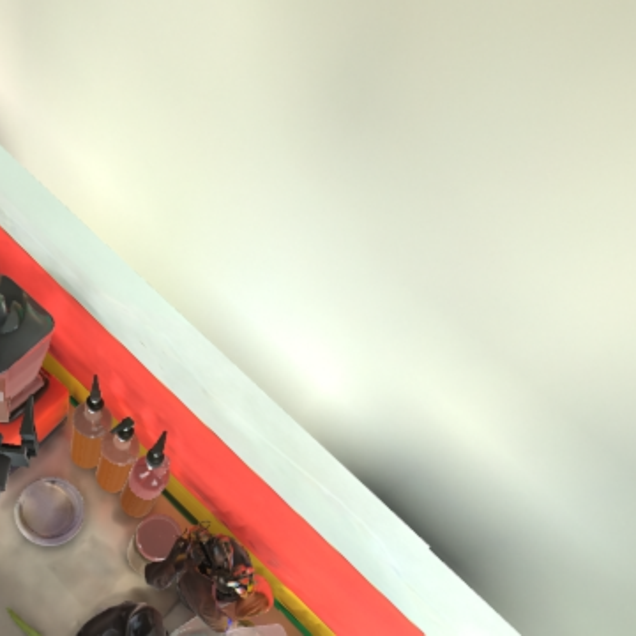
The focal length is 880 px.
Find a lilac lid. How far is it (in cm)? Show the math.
Pixel: (60, 516)
Edge pixels: (14, 511), (84, 511)
Size in pixels = 84 - 14 = 70 px
Actual size ≈ 13.1 cm
Distance = focal length × actual size / size in pixels = 880 × 13.1 / 70 = 164.7 cm
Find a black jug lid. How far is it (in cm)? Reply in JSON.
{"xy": [7, 348], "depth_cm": 136.7}
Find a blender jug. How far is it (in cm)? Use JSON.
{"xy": [13, 394], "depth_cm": 154.4}
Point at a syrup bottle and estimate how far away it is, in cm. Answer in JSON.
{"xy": [85, 456], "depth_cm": 167.9}
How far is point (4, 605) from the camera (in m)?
1.610
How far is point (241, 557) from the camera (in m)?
1.606
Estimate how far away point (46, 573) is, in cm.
164.7
